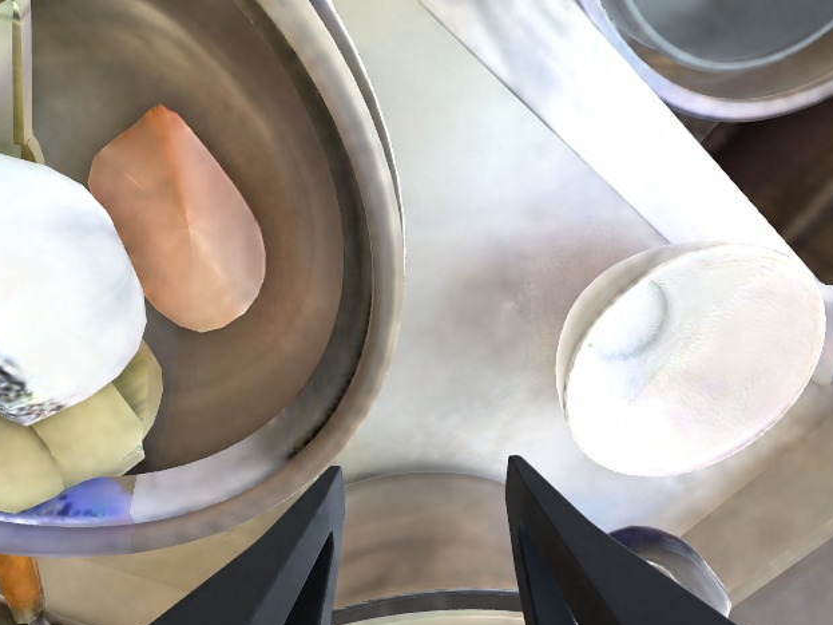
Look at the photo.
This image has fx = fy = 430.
How far must the jaws travel forward to reach the level of the white oval dish at 705,329?
5.9 inches
Gripper needs to face the surface at 689,141. What's the shift across and up/down?
right by 5.7 inches, up by 2.9 inches
Relative move from jaws to the surface at 88,549?
left by 5.7 inches, down by 3.3 inches, forward by 1.9 inches
How far across, left or right, is the white oval dish at 705,329 from the jaws?
right by 6.8 inches
The surface at 689,141 is how far from the camera?
9.3 inches
